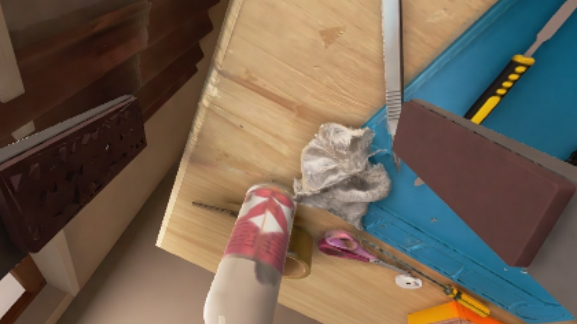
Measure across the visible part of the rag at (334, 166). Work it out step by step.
Physical size: about 8.4 cm
Edge pixels: (302, 152), (390, 190)
Size in the image = sqrt((390 - 302)^2 + (190 - 152)^2) = 96 px
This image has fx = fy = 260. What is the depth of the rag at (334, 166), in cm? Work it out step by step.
Distance from the camera = focal length * physical size / size in the image = 260 * 8.4 / 96 = 22.8 cm
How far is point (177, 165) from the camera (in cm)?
131.7
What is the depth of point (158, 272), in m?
0.99
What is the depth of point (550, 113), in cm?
16.7
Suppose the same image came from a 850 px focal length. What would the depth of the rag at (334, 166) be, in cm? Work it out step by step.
Distance from the camera = focal length * physical size / size in the image = 850 * 8.4 / 96 = 74.4 cm
